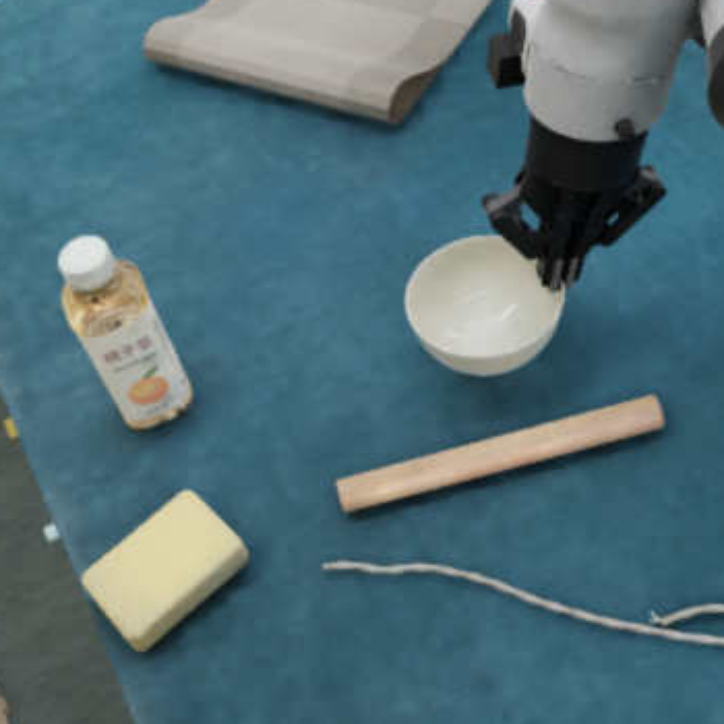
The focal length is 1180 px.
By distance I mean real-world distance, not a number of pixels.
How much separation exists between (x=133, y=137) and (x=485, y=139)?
35.7 cm

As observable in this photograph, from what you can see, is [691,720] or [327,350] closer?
[691,720]

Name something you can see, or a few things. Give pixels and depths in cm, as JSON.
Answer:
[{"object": "wooden stick", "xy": [420, 474], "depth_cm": 87.7}, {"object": "yellow sponge", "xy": [166, 559], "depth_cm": 85.6}, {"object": "placemat", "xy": [354, 56], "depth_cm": 117.5}, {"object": "white bowl", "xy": [468, 309], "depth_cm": 96.6}, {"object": "bottle", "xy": [123, 340], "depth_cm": 88.6}]

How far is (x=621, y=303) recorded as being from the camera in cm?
97.2

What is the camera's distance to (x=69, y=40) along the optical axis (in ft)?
4.322

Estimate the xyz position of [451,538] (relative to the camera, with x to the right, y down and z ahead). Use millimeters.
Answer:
(65, 130, 869)

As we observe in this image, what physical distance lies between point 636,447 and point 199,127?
1.832 ft

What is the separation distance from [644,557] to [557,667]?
3.99 inches

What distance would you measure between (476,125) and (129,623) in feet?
1.867

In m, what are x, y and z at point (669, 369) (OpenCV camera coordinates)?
(0.231, 0.006, 0.927)

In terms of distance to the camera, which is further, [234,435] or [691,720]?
[234,435]

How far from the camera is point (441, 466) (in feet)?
2.880

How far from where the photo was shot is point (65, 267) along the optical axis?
2.775 feet

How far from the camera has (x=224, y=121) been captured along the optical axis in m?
1.189

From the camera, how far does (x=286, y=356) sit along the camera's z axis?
0.995 m

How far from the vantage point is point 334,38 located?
1221mm

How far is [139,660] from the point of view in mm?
848
